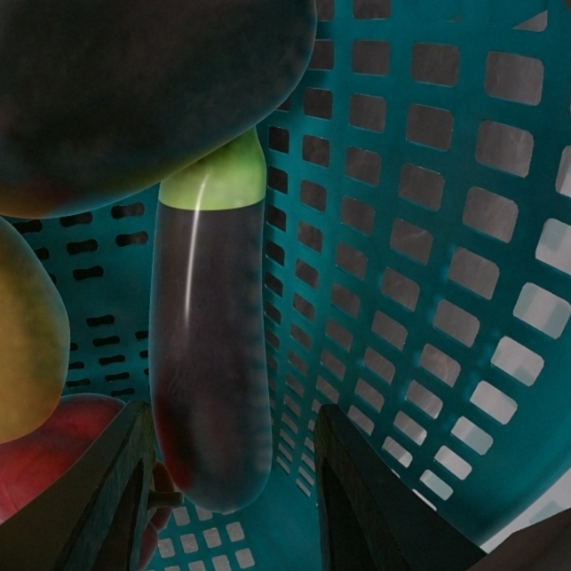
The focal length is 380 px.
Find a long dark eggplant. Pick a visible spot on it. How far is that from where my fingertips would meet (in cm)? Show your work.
Where the fingertips would meet: pixel (234, 421), depth ~ 9.7 cm
Long dark eggplant: pixel (192, 319), depth ~ 8.7 cm
Forward = object depth - fingertip depth = 8.7 - 9.7 = -1.0 cm
Right of the fingertips ~ -0.9 cm
Down from the fingertips ~ -3.1 cm
Distance = sqrt(forward**2 + right**2 + down**2) = sqrt((-1.0)**2 + (-0.9)**2 + (-3.1)**2) = 3.4 cm
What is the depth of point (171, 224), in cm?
8.3
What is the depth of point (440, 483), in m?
0.28
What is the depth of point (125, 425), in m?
0.08
